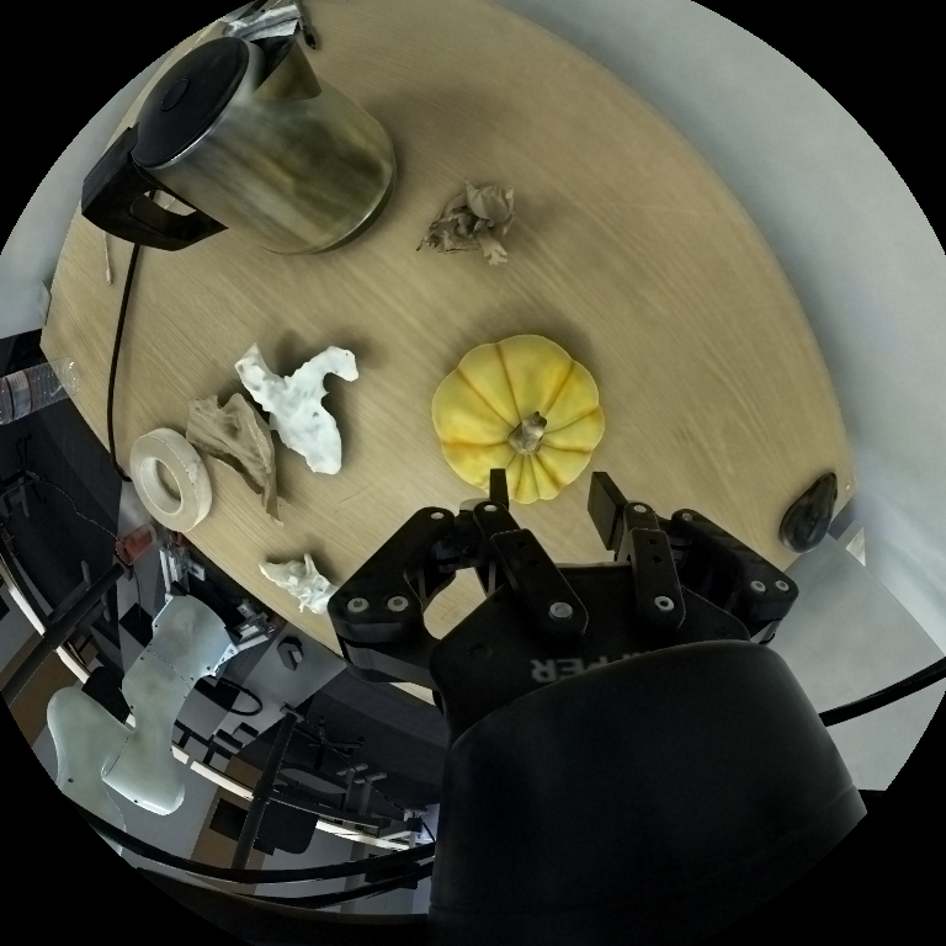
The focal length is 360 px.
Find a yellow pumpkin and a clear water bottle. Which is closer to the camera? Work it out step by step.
Yellow pumpkin: pixel (517, 398), depth ≈ 23.5 cm
Clear water bottle: pixel (76, 383), depth ≈ 28.2 cm
Compare the depths: 23.5 < 28.2
Closer to the camera: yellow pumpkin
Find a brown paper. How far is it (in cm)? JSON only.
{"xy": [253, 453], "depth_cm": 31.6}
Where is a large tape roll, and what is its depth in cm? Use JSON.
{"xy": [197, 498], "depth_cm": 32.3}
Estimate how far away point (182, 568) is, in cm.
49.6
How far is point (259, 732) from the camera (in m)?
0.817
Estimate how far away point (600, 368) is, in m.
0.286
